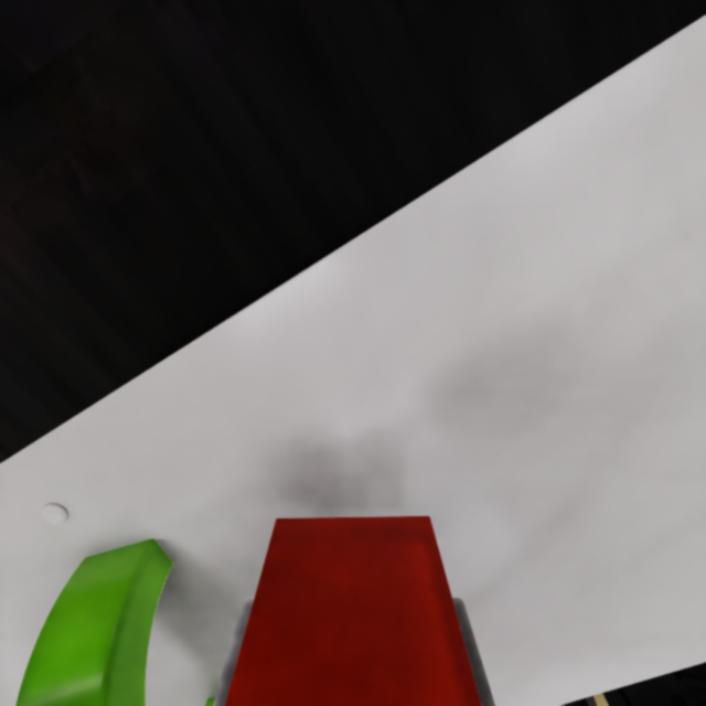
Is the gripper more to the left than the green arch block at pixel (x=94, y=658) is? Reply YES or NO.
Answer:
NO
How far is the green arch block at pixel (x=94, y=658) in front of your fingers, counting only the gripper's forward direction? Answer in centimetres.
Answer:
Approx. 1 centimetre.
